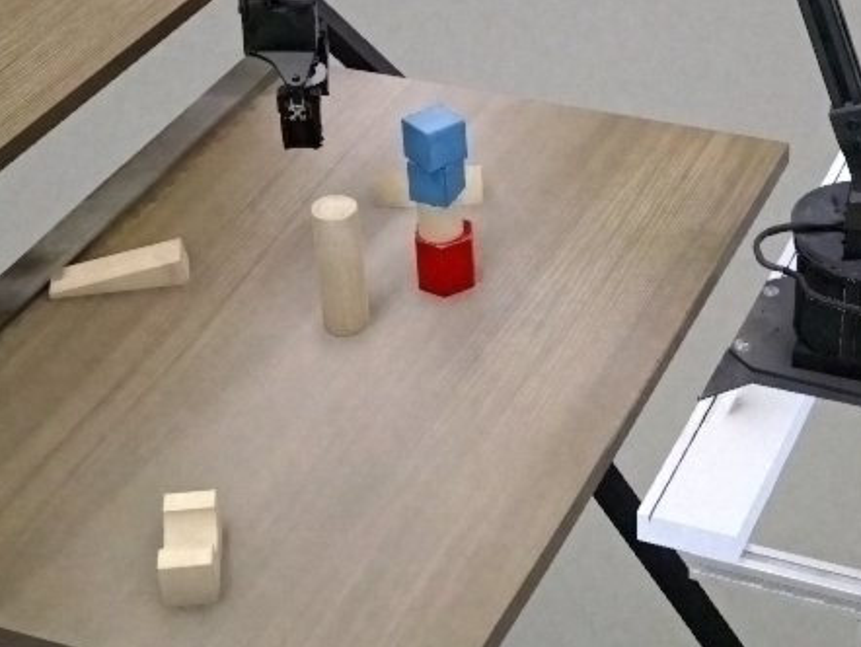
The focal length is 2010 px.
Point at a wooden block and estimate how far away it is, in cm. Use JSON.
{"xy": [123, 266], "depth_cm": 135.0}
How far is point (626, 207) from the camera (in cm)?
142.4
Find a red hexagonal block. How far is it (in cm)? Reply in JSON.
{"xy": [445, 266], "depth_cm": 131.7}
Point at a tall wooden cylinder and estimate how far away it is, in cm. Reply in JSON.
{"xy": [341, 295], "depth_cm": 127.7}
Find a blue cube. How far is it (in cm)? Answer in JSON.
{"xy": [439, 137], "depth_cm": 127.3}
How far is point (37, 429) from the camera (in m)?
1.217
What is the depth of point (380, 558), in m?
1.108
